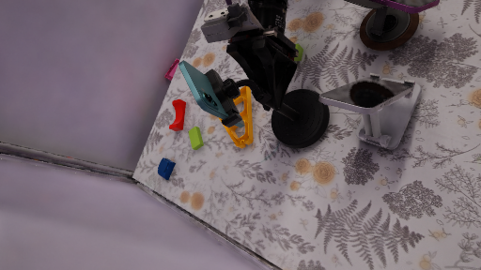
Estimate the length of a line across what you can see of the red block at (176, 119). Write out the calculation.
True span ~ 8.0 cm
Edges: (175, 131), (179, 99)
Span in the image = sqrt((179 - 175)**2 + (131 - 99)**2) = 32 px
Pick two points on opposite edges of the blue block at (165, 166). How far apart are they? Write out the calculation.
True span ~ 4.6 cm
Edges: (161, 177), (169, 159)
Span in the image = sqrt((169 - 161)**2 + (177 - 159)**2) = 20 px
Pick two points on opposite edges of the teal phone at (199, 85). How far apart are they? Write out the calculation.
True span ~ 7.8 cm
Edges: (185, 60), (216, 116)
Span in the image = sqrt((216 - 185)**2 + (116 - 60)**2) = 64 px
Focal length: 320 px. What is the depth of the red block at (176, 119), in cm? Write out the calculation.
Depth = focal length * true span / span in the image = 320 * 8.0 / 32 = 80.0 cm
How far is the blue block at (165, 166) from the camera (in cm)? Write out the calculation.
Depth = focal length * true span / span in the image = 320 * 4.6 / 20 = 73.6 cm
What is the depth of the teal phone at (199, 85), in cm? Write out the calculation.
Depth = focal length * true span / span in the image = 320 * 7.8 / 64 = 39.0 cm
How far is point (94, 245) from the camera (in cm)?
41.3
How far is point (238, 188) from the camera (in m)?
0.64
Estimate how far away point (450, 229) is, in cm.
42.4
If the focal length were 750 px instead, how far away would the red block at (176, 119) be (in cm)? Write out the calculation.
Depth = focal length * true span / span in the image = 750 * 8.0 / 32 = 187.5 cm
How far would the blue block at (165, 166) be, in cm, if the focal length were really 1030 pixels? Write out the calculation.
Depth = focal length * true span / span in the image = 1030 * 4.6 / 20 = 236.9 cm
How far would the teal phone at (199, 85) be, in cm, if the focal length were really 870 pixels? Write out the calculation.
Depth = focal length * true span / span in the image = 870 * 7.8 / 64 = 106.0 cm
